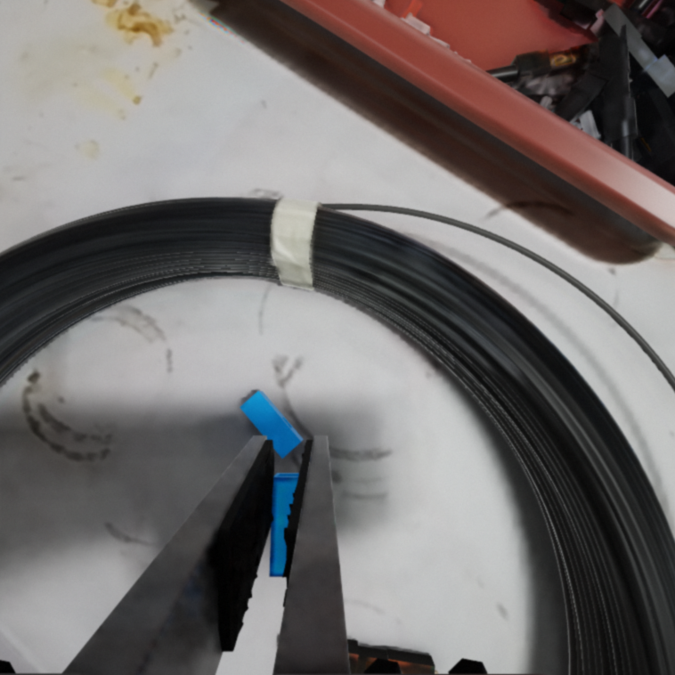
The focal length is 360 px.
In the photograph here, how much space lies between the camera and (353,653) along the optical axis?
124 mm

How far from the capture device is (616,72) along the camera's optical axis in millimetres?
138

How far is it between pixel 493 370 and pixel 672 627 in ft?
0.260

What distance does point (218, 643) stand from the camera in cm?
6.3

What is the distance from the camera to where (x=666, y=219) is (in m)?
0.121

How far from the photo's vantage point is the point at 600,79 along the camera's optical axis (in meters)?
0.139

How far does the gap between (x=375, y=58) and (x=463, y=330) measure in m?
0.114

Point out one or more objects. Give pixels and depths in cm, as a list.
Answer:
- black cable coil (511,360): 10.8 cm
- blue connector housing (264,419): 13.8 cm

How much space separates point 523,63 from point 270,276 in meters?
0.140

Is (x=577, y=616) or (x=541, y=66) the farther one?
(x=541, y=66)

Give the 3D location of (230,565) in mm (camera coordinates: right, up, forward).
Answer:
(-19, -41, 63)

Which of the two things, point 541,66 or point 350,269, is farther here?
point 541,66

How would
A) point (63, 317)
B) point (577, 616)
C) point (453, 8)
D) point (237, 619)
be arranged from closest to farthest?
point (237, 619) < point (577, 616) < point (63, 317) < point (453, 8)

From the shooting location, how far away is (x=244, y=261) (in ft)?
0.438

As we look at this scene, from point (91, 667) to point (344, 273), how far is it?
10.7 centimetres

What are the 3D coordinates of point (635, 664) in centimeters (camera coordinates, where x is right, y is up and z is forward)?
(8.2, -9.0, 9.8)

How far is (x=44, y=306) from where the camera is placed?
0.128 metres

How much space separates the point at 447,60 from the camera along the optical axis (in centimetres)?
13.0
